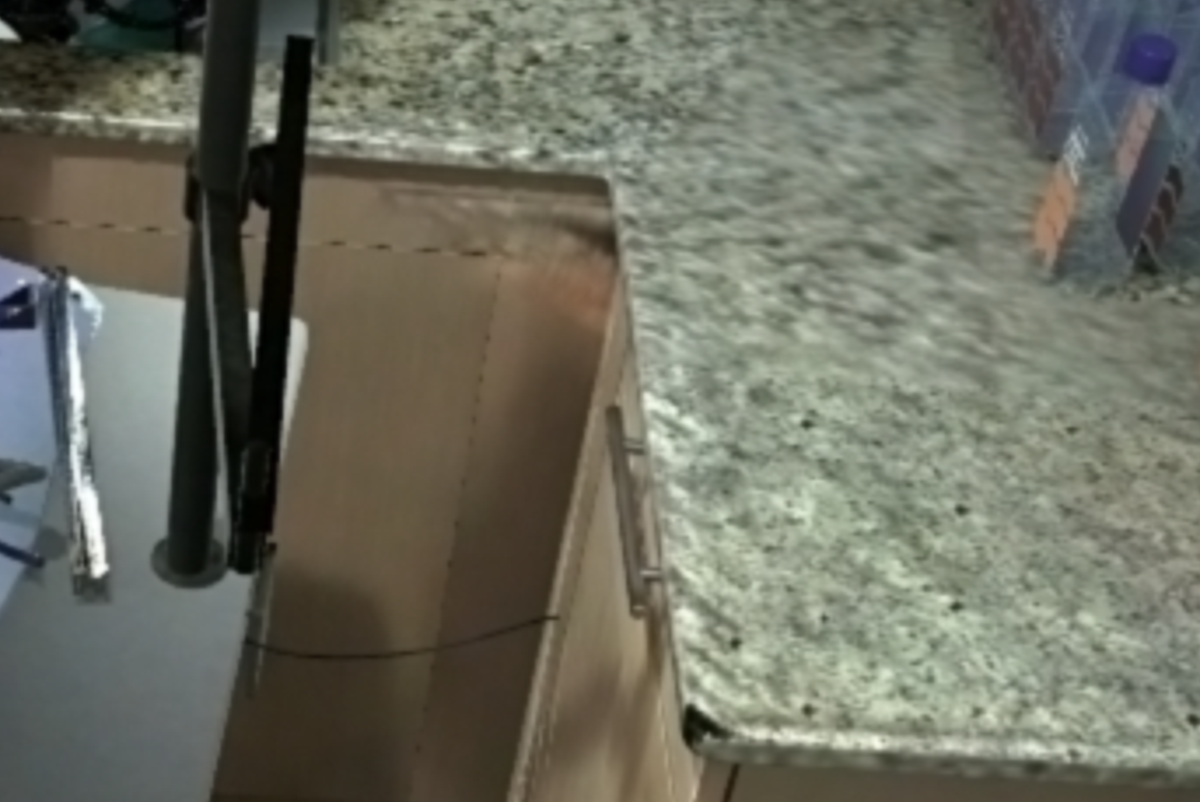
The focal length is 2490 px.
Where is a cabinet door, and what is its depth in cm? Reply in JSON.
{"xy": [600, 733], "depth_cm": 187.6}
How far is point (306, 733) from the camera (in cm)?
228.4
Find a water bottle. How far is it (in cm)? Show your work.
Location: (1082, 190)
Edges: (1072, 283), (1141, 84)
Size in pixels = √((1141 − 1072)² + (283 − 84)²) = 211 px
Actual size ≈ 15.3 cm
Distance from the camera = focal length × actual size ÷ size in pixels = 2490 × 15.3 ÷ 211 = 180.6 cm
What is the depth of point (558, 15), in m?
1.979
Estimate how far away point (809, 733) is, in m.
1.428
